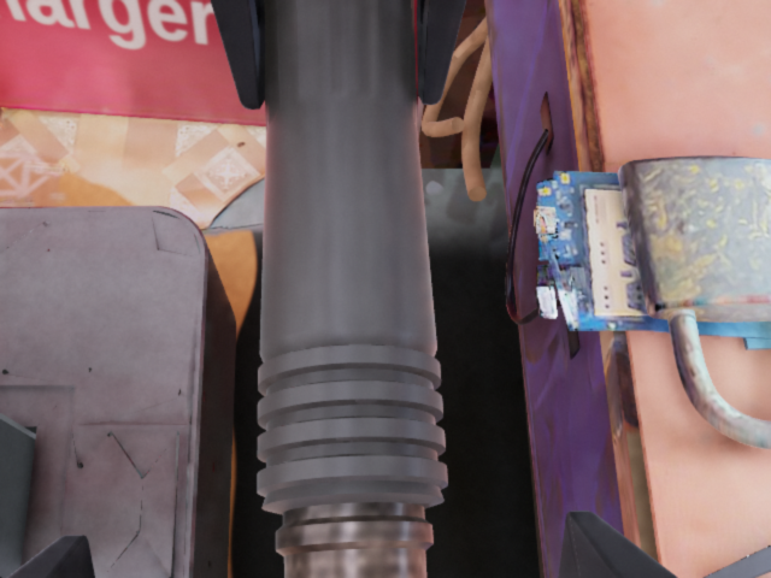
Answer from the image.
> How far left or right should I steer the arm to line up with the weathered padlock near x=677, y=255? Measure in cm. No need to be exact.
9 right
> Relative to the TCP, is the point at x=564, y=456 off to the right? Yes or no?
Yes.
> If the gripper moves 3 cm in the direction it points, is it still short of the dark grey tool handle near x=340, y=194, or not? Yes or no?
Yes.
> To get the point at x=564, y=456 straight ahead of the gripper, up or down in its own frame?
down
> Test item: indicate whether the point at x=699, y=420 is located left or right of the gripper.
right
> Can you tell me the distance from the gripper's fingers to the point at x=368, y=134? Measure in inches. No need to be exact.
3
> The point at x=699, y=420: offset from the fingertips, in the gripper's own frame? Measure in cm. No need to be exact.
9 right, 5 down and 10 forward
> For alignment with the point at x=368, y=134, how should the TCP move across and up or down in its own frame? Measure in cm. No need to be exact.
1 right and 3 up
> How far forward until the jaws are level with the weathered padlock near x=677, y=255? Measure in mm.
116
